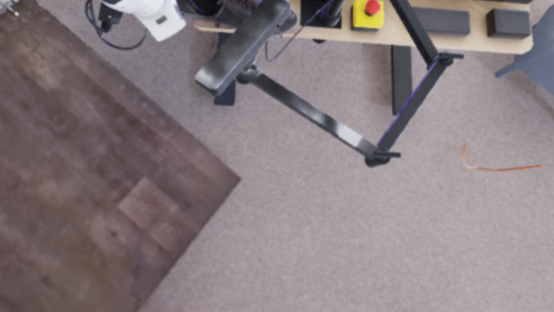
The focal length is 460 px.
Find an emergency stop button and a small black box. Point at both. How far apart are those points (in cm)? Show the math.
Emergency stop button: pixel (363, 20), depth ≈ 115.5 cm
Small black box: pixel (515, 21), depth ≈ 121.6 cm
Gap in the image plane ≈ 41.4 cm
Depth gap = 121.6 - 115.5 = 6.1 cm
Distance = √(gap in the image plane² + depth gap²) = √(41.4² + 6.1²) = 41.8 cm
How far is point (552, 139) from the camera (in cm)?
205.2
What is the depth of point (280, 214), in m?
1.831
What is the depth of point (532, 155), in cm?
202.3
